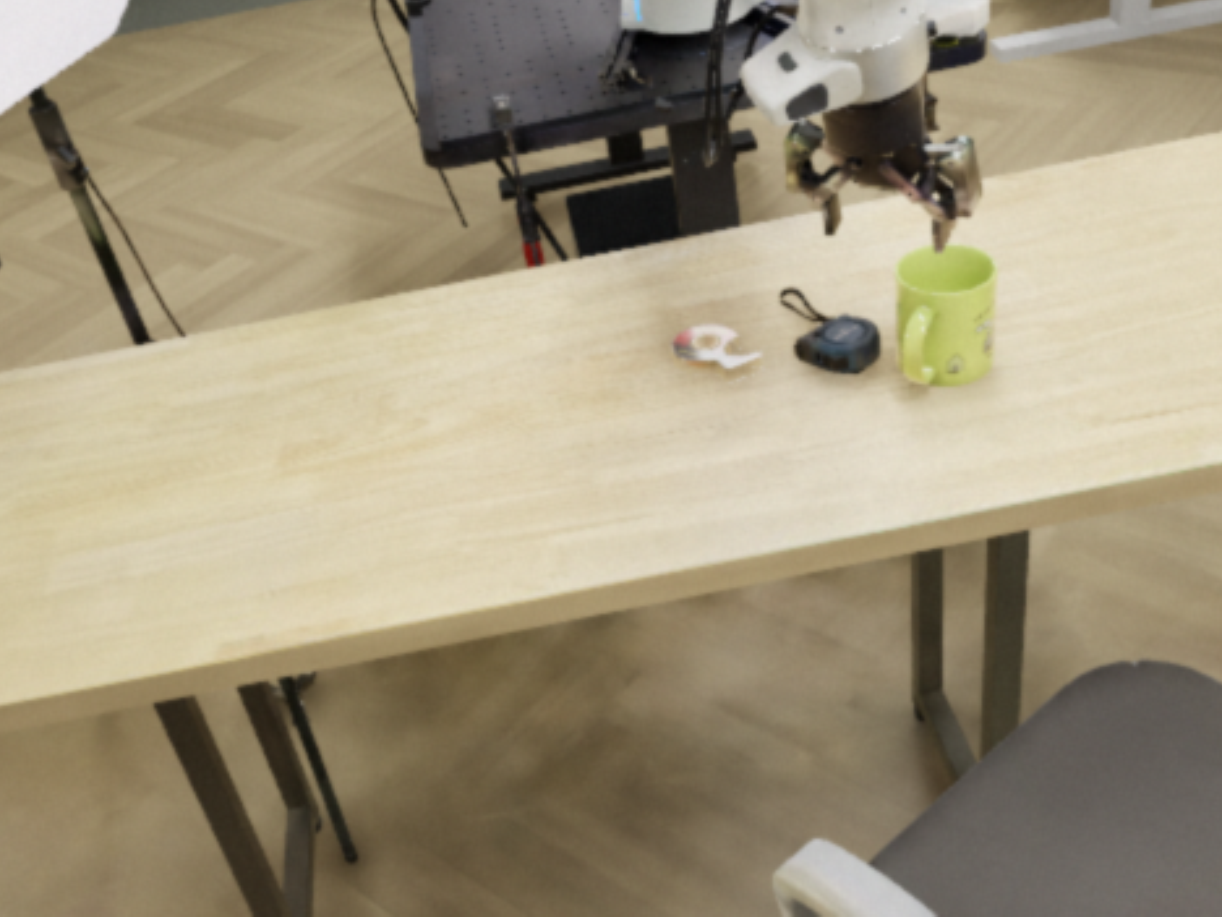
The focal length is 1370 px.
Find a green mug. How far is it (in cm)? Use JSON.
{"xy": [954, 296], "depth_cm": 114.4}
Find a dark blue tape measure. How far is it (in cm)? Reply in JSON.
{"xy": [829, 340], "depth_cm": 122.4}
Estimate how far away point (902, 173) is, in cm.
104.0
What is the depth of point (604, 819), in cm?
171.1
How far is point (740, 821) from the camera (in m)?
1.68
